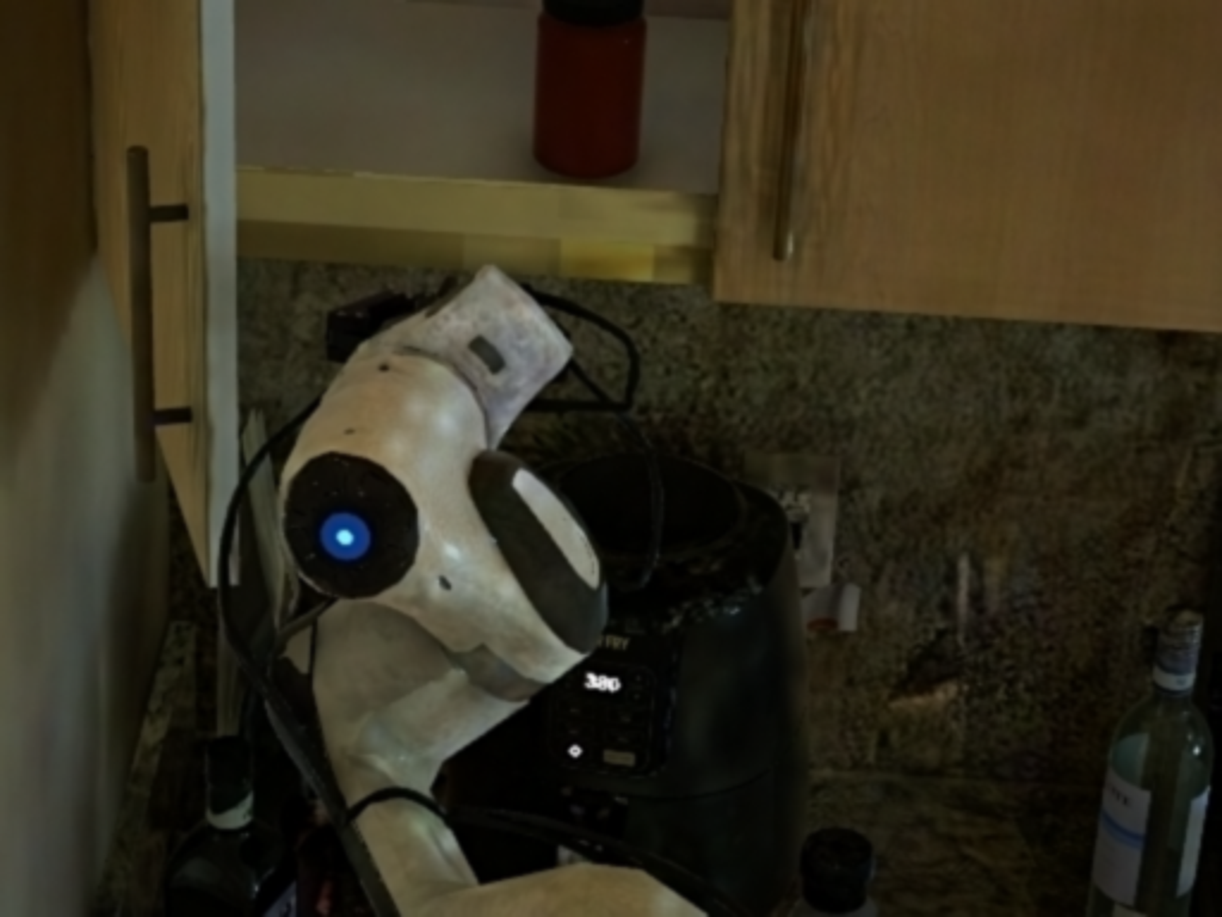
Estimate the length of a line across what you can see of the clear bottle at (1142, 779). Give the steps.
Physical size ≈ 7.6 cm
Endpoints: (1105, 774), (1209, 789)
Size in pixels = √((1209 − 1105)² + (789 − 774)²) = 105 px
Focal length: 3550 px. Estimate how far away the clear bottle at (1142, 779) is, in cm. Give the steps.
Distance = focal length × physical size / size in pixels = 3550 × 7.6 / 105 = 257.0 cm
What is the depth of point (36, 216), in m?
2.13
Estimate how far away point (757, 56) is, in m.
2.24
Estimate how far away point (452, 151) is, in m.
2.34
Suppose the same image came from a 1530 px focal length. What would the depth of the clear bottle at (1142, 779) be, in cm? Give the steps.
Distance = focal length × physical size / size in pixels = 1530 × 7.6 / 105 = 110.7 cm
